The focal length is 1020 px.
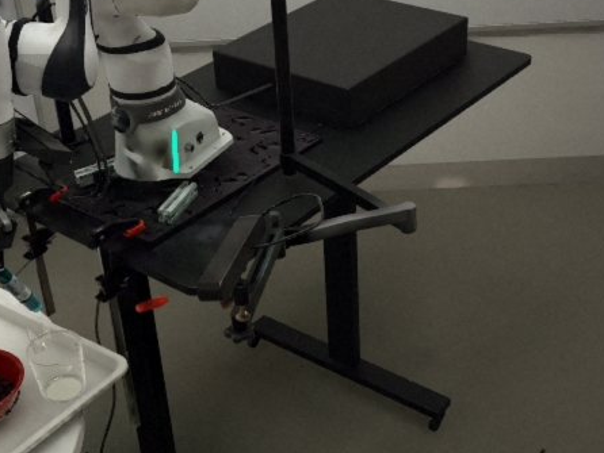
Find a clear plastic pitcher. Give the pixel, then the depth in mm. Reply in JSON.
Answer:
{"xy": [60, 384], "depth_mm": 1502}

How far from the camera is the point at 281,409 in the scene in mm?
2568

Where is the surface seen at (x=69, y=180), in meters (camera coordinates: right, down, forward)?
(-0.426, -0.084, 1.867)

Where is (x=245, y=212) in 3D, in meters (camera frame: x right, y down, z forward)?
(-0.097, -0.023, 1.757)

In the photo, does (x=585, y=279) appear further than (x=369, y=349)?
Yes

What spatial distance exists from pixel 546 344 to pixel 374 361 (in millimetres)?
462

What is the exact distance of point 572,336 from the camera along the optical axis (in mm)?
2753

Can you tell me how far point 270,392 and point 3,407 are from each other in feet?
4.00

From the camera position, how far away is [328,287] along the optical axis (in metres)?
2.50

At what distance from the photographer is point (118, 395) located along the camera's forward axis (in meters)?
2.64

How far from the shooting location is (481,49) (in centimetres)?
230.0

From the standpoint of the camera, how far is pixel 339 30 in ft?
7.22

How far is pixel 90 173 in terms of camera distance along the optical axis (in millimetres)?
1837

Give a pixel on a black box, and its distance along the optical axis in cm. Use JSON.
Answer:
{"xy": [366, 70], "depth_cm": 201.2}

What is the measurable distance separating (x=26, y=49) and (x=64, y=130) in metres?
0.68

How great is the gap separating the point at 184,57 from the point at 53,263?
76.3 cm

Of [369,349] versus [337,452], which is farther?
[369,349]

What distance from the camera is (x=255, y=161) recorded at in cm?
188.9

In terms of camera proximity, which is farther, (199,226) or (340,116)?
(340,116)
